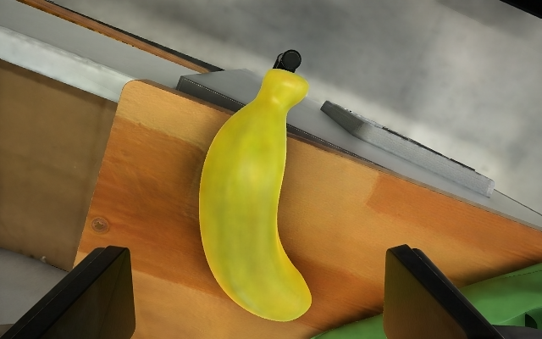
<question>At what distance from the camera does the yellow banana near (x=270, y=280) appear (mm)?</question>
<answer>134 mm</answer>
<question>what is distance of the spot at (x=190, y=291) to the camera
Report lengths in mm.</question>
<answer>168 mm</answer>
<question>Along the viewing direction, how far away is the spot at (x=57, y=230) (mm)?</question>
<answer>266 mm</answer>
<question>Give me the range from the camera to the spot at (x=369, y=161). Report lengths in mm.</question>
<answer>169 mm</answer>
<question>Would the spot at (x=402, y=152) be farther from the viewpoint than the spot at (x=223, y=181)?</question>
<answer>yes</answer>
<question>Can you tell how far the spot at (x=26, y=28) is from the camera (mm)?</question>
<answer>175 mm</answer>
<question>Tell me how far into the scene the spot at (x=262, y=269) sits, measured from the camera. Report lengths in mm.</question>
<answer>131 mm</answer>
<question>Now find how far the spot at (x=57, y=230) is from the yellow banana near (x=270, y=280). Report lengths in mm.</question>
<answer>197 mm</answer>
